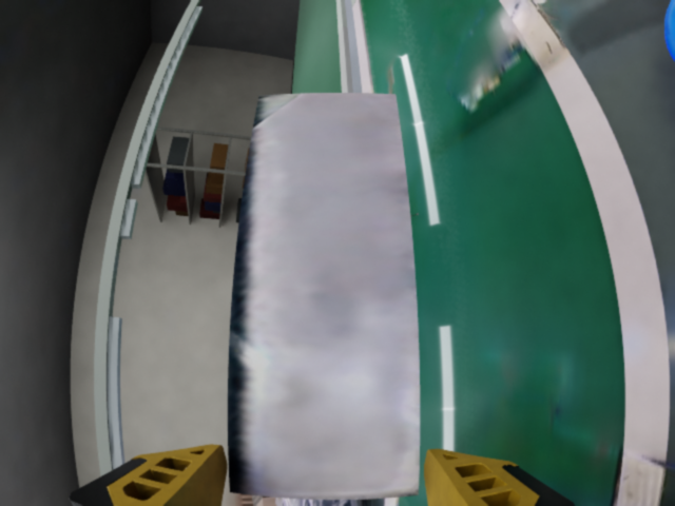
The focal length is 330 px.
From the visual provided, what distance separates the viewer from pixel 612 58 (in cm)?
18.2

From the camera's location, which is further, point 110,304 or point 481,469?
point 110,304

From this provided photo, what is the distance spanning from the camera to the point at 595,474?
0.173 m

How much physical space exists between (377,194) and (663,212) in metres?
0.218

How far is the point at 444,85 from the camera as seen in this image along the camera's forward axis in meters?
0.430

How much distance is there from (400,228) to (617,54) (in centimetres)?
26.8

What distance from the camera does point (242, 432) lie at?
11.8 centimetres

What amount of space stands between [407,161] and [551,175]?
11.09 inches

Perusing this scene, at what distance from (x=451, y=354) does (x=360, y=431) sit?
11.85 inches

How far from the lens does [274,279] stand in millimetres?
139

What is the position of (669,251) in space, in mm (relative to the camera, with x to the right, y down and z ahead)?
(235, -1, 151)

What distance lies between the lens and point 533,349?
270 millimetres

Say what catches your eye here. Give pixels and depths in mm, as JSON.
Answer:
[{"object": "white conveyor rail", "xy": [637, 257], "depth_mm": 176}, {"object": "grey rectangular block", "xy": [325, 226], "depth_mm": 146}]

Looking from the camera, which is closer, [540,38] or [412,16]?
[540,38]

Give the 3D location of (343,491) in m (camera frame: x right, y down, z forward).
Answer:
(0.002, 0.096, 0.110)

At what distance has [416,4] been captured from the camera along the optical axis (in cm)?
50.3

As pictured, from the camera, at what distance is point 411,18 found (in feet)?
1.700

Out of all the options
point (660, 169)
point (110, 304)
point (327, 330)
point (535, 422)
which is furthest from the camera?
point (110, 304)
